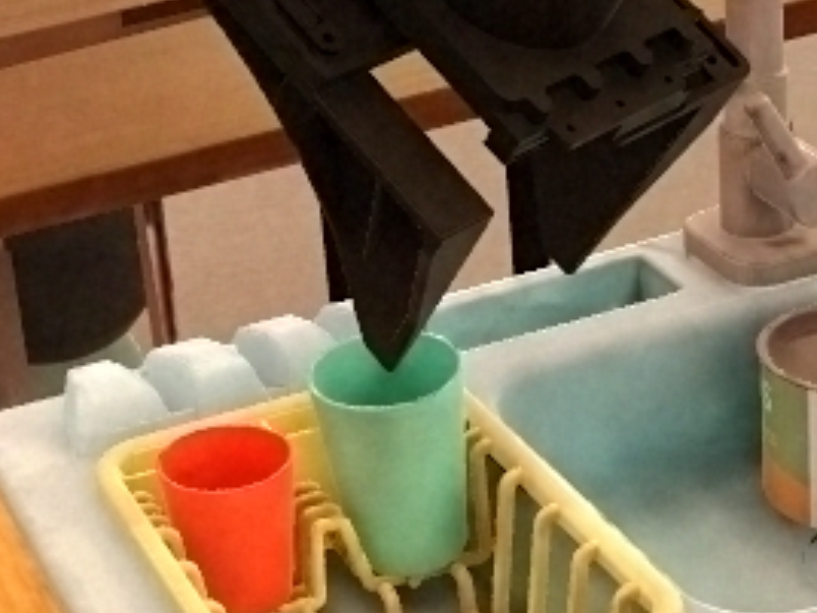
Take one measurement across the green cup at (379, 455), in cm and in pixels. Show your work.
Actual size ≈ 4.5 cm
Endpoints: (326, 457), (465, 452)
Size in the image = sqrt((465 - 326)^2 + (457 - 452)^2) = 139 px
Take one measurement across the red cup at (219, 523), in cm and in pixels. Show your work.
Actual size ≈ 3.8 cm
Endpoints: (170, 523), (291, 523)
Size in the image = 291 - 170 = 121 px
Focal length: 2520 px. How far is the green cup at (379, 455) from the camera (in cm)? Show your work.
Distance from the camera = focal length * actual size / size in the image = 2520 * 4.5 / 139 = 81.6 cm
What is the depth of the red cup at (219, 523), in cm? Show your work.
Distance from the camera = focal length * actual size / size in the image = 2520 * 3.8 / 121 = 79.1 cm
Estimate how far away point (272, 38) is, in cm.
66.3
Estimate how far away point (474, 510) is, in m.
0.833
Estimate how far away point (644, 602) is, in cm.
72.8
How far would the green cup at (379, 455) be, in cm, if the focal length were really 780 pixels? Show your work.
Distance from the camera = focal length * actual size / size in the image = 780 * 4.5 / 139 = 25.3 cm
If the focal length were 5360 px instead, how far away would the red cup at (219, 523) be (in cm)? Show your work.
Distance from the camera = focal length * actual size / size in the image = 5360 * 3.8 / 121 = 168.3 cm
